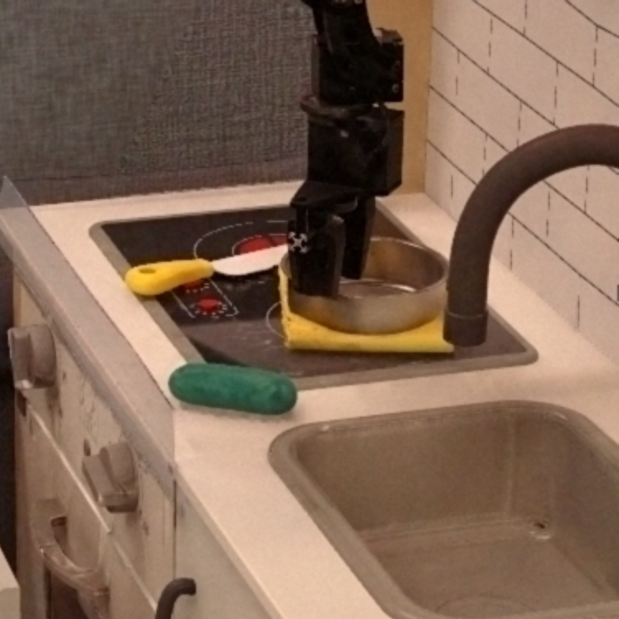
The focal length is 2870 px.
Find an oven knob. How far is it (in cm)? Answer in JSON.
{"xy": [40, 363], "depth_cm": 177.9}
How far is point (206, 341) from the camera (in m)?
1.649
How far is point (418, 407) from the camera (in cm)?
157.4
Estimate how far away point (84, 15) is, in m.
1.912
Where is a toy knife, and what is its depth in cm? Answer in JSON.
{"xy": [173, 272], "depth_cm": 171.5}
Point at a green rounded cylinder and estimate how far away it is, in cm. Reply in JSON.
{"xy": [247, 384], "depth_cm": 155.1}
